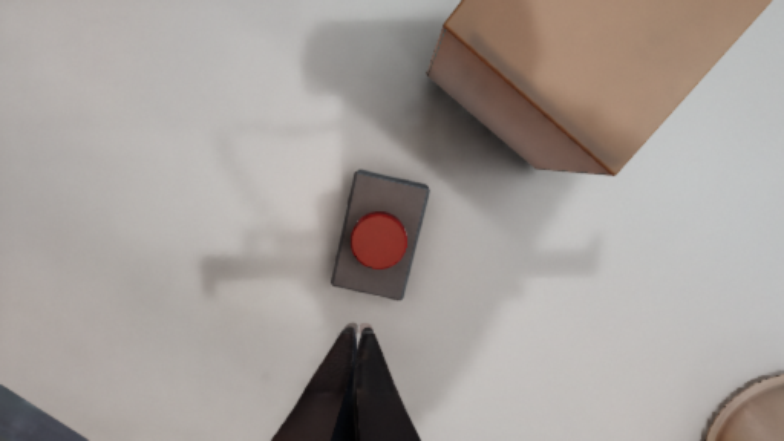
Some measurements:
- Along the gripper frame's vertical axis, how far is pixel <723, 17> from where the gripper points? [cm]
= up: 7.8
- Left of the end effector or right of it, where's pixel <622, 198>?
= right
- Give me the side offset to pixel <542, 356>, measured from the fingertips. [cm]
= right: 8.4
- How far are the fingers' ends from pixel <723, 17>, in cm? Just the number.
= 13.1
